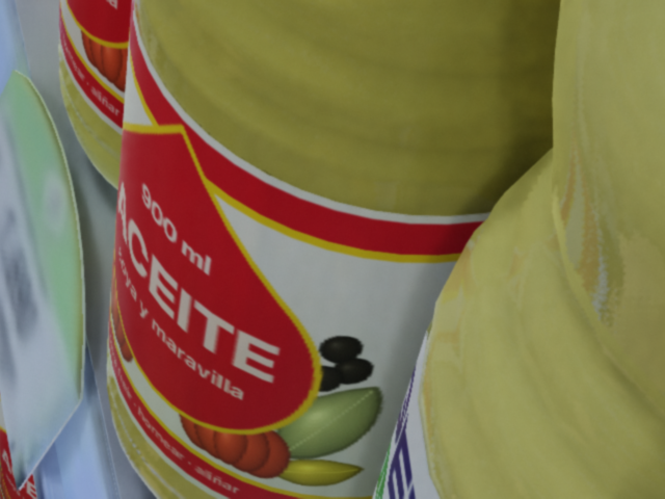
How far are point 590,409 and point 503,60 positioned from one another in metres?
0.053

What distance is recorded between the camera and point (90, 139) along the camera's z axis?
0.364 meters

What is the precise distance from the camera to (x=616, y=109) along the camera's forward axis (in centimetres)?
15.6

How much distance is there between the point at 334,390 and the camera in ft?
0.887

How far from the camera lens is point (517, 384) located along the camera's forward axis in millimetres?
195

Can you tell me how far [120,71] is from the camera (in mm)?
339

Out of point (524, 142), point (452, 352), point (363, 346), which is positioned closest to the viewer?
point (452, 352)

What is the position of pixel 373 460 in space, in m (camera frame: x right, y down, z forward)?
(0.007, 0.034, 0.287)

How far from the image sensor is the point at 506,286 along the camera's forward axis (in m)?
0.201

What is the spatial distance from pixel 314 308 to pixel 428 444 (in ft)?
0.147

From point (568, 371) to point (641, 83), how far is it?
1.71 inches

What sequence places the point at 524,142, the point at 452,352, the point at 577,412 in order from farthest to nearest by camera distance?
the point at 524,142
the point at 452,352
the point at 577,412

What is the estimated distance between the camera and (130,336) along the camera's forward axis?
0.297 metres

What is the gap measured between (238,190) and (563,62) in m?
0.084

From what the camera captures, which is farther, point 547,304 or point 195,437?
point 195,437

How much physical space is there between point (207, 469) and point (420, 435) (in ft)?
0.295

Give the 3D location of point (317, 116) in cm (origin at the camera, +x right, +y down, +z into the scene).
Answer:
(-0.2, -1.7, 22.6)

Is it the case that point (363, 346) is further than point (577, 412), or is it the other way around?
point (363, 346)

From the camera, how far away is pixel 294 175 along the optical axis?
0.771 ft

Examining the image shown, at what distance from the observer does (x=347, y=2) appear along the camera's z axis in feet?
0.703

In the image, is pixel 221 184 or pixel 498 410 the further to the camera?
pixel 221 184

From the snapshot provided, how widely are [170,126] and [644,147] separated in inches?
4.21

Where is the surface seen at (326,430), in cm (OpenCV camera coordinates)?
(-0.1, 2.9, 28.0)
